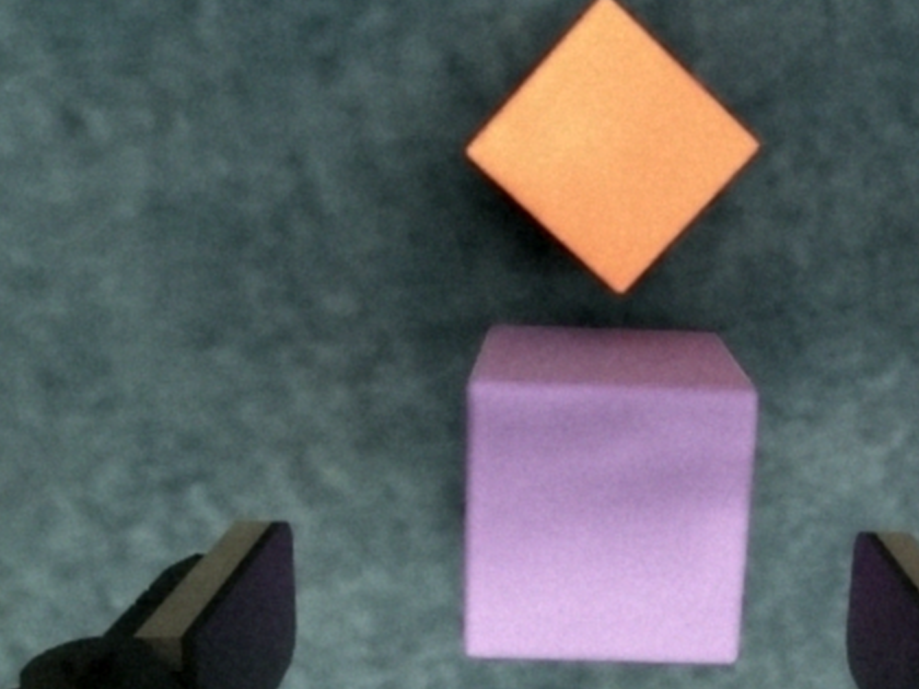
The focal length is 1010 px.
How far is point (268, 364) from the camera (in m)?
0.221
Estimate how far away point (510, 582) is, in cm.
17.9
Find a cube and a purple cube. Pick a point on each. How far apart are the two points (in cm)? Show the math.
Cube: pixel (613, 106), depth ≈ 17.6 cm
Purple cube: pixel (602, 521), depth ≈ 17.6 cm
Offset across the image ≈ 7.2 cm
Depth offset = 17.6 - 17.6 = 0.0 cm
Distance = sqrt(offset across the image^2 + depth offset^2) = sqrt(7.2^2 + 0.0^2) = 7.2 cm
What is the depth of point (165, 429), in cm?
22.4
